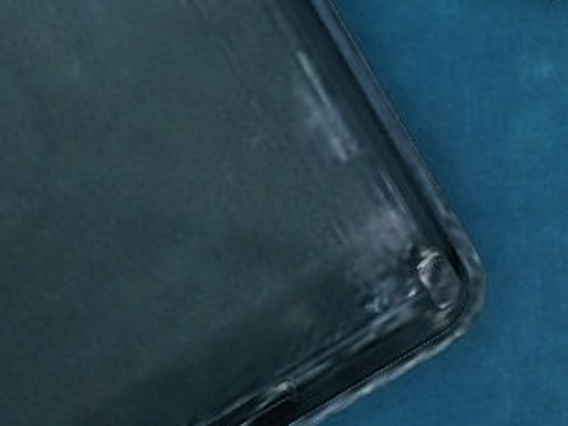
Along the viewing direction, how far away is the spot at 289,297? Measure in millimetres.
roughly 453 mm
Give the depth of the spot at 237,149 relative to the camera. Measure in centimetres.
roughly 44.3 cm
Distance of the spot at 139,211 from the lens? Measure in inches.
roughly 17.5 in
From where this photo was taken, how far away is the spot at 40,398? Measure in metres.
roughly 0.457 m
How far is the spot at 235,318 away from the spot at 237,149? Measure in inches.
roughly 2.1 in
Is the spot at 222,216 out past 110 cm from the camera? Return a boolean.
false
